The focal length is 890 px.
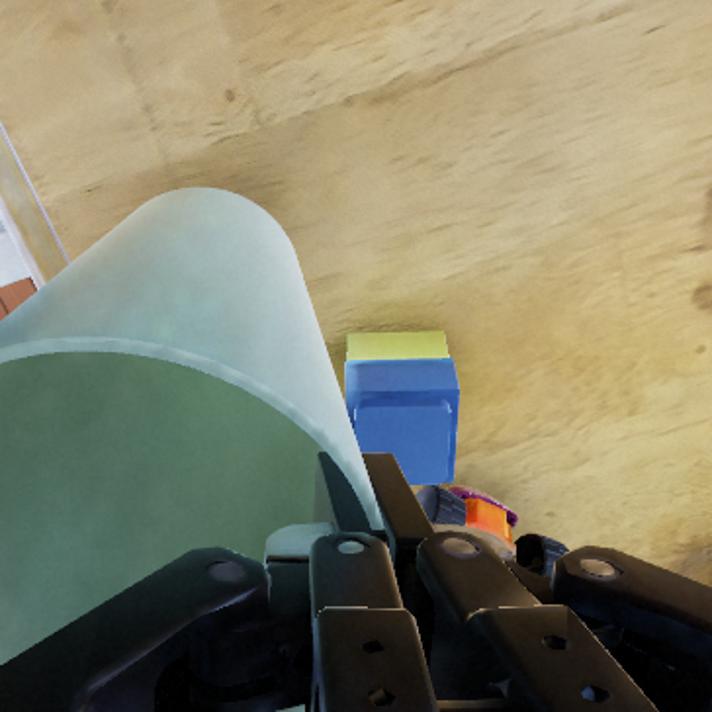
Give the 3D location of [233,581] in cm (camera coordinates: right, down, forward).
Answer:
(-1.6, 3.0, 11.5)

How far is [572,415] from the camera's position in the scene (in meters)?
0.307

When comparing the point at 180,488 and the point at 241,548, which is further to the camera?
the point at 180,488

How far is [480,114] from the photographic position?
0.260 metres

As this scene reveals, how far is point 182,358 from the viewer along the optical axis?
0.123m

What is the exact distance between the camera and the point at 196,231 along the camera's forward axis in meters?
0.191

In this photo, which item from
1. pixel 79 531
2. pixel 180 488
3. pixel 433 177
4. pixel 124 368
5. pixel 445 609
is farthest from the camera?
pixel 433 177

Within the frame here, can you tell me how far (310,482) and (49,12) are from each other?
0.488 feet

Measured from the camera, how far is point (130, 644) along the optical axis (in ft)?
0.328

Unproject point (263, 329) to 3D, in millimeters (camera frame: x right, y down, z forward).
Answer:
(-16, -4, 149)

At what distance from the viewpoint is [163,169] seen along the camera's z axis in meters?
0.264

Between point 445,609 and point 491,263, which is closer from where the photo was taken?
point 445,609

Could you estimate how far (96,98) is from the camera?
0.254 meters

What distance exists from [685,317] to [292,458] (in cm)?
14.5

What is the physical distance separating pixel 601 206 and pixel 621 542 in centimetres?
12.8

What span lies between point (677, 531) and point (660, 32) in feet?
0.561

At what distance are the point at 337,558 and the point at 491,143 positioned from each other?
0.171 metres

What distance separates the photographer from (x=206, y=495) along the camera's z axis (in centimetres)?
21.9

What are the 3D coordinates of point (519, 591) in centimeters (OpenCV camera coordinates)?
(2.2, 3.1, 11.9)

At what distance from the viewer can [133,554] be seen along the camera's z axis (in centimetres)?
20.0

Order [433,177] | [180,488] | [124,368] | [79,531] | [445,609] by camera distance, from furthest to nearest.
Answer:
[433,177] → [124,368] → [180,488] → [79,531] → [445,609]

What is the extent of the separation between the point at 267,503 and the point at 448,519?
0.082 meters
